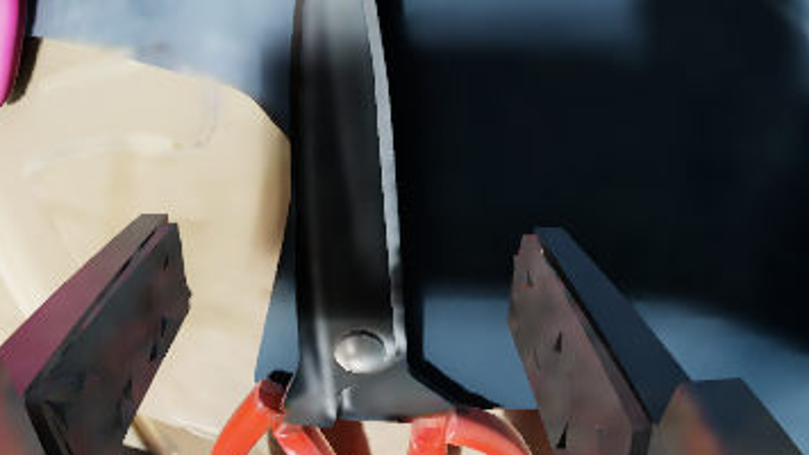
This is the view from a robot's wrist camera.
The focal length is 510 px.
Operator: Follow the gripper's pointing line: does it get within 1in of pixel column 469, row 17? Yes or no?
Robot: no
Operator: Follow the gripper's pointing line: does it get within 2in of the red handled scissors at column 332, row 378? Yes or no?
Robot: yes
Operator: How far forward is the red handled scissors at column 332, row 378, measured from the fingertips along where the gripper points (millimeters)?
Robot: 17mm
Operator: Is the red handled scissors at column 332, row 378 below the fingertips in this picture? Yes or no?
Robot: yes
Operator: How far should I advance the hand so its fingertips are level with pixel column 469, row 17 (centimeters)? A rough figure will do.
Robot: 3cm
